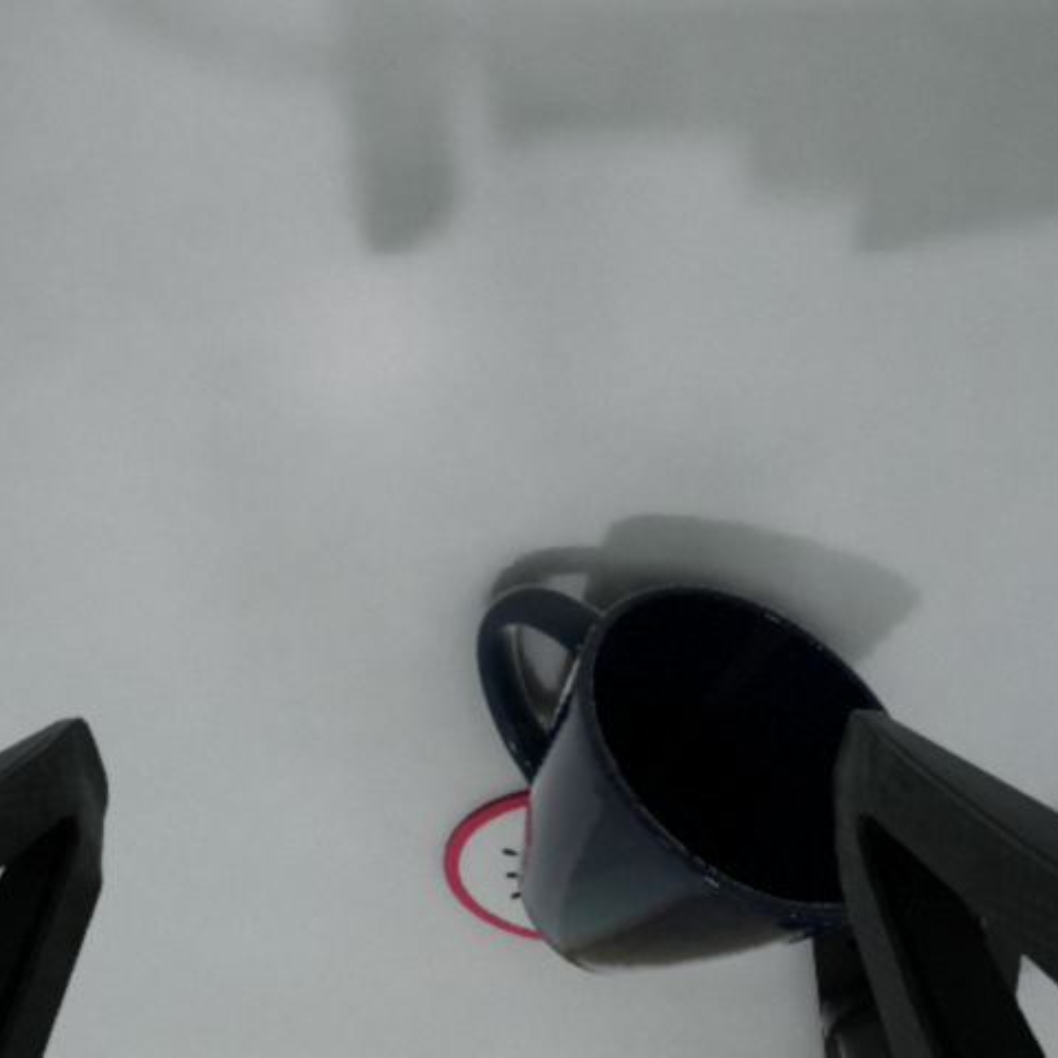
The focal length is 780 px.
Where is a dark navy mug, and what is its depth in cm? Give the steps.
Position in the image: (629, 847)
Endpoints: (664, 586), (734, 958)
Size in pixels = √((734 - 664)² + (958 - 586)²) = 379 px
Physical size ≈ 8.9 cm
Depth = focal length · physical size / size in pixels = 780 · 8.9 / 379 = 18.3 cm
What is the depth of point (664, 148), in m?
0.160
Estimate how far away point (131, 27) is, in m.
0.155
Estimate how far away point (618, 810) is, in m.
0.166
